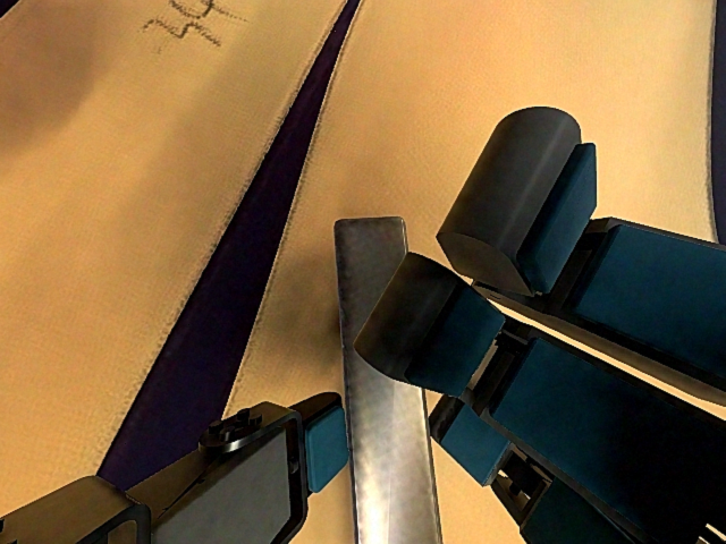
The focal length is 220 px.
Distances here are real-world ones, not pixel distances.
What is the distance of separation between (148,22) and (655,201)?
40.6 cm

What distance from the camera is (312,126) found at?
0.529 ft

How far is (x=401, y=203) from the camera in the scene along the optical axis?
15.2 centimetres

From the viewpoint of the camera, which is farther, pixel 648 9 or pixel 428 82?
pixel 648 9

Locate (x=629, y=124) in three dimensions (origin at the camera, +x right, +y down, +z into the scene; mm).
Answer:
(215, -120, 174)

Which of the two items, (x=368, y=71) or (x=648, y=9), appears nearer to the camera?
(x=368, y=71)

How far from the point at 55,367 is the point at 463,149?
0.293 metres

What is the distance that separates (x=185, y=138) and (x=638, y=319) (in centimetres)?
22.8

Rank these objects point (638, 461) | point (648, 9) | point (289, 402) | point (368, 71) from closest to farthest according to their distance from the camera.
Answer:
point (638, 461), point (289, 402), point (368, 71), point (648, 9)

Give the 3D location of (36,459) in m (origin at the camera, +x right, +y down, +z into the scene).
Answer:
(-0.176, 0.101, 0.116)

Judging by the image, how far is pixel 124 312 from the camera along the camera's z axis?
5.08 inches

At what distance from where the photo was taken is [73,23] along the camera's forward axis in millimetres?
157

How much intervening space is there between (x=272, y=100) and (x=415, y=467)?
228 millimetres

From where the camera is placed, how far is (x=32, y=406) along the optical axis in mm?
119

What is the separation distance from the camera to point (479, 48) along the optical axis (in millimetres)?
174

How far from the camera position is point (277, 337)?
13.5 cm

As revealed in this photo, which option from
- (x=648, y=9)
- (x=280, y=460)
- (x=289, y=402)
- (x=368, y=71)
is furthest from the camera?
(x=648, y=9)

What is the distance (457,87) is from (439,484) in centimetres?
27.5

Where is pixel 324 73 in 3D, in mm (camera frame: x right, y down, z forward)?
(-30, -156, 168)

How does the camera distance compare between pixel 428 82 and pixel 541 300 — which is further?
pixel 428 82

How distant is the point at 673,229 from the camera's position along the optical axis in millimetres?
162

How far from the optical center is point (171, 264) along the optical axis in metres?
0.134

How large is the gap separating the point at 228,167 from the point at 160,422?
0.539 feet
